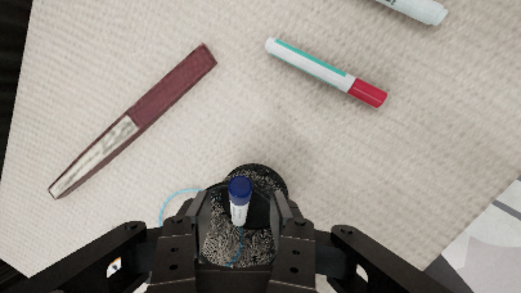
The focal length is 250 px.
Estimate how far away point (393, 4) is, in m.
0.23
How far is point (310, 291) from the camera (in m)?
0.06
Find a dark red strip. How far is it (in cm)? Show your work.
Location: (140, 124)
Edges: (122, 113), (141, 134)
Apparent size = √((141 − 122)² + (134 − 113)²) = 28 px
Real size ≈ 3.6 cm
Distance = focal length × real size ÷ apparent size = 250 × 3.6 ÷ 28 = 32.1 cm
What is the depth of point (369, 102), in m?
0.25
